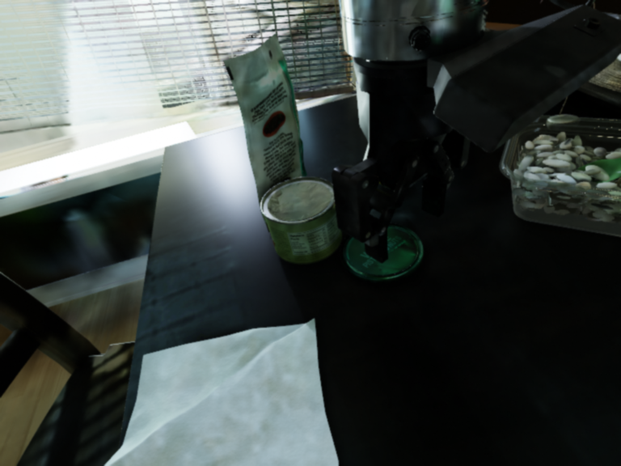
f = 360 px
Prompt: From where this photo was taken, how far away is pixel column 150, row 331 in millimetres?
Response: The camera is 372 millimeters from pixel column 150, row 331.

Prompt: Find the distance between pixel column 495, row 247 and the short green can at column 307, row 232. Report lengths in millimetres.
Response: Around 198 millimeters.

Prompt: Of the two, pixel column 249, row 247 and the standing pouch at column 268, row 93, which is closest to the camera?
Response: The standing pouch at column 268, row 93 is the nearer one.

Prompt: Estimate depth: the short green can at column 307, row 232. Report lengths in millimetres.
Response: 376 millimeters, roughly.

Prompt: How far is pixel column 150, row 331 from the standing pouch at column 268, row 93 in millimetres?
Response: 273 millimeters or so.

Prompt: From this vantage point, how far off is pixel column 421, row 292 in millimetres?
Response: 351 millimeters or so.

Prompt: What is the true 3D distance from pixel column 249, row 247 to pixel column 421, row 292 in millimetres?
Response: roughly 210 millimeters

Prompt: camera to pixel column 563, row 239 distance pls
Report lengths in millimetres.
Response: It's 370 millimeters away.

